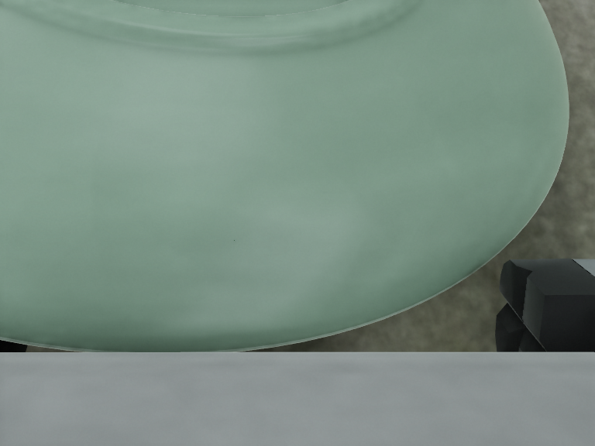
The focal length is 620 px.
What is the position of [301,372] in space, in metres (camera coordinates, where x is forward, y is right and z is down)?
(0.045, 0.000, 0.011)

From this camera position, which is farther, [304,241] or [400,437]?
[304,241]

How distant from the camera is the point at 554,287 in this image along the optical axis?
0.278ft

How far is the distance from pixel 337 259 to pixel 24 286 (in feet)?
0.132

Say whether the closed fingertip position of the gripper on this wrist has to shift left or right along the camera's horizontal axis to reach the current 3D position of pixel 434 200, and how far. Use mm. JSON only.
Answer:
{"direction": "right", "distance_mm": 27}

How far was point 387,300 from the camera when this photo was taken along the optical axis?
0.090m

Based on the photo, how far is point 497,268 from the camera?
0.518 feet

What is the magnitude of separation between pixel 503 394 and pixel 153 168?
5.4 centimetres

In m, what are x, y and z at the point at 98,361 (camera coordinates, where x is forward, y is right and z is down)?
(0.047, -0.015, 0.011)

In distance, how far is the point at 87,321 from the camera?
7.7cm

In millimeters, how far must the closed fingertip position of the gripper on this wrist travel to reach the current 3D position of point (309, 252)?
21

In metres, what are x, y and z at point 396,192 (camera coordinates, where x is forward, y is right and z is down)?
(0.092, 0.015, -0.004)

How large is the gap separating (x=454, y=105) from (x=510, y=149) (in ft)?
0.045

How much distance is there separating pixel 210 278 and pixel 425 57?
5.3 centimetres

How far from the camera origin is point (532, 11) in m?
0.135

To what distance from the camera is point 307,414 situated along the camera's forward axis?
0.130 feet

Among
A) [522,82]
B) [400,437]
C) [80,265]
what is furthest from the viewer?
[522,82]

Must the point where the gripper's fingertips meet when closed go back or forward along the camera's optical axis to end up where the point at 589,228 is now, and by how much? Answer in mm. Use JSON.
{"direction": "forward", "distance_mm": 60}

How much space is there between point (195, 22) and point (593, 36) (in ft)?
0.451

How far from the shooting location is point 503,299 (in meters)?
0.156

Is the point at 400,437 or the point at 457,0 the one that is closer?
the point at 400,437

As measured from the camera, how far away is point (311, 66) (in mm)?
94

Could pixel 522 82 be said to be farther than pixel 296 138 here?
Yes

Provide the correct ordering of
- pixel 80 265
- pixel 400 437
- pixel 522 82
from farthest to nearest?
pixel 522 82 > pixel 80 265 > pixel 400 437

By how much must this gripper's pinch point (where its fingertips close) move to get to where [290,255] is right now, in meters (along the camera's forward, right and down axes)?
(-0.019, 0.005, -0.008)

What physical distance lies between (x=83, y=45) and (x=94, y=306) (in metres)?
0.036

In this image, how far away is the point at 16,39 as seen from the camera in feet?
0.275
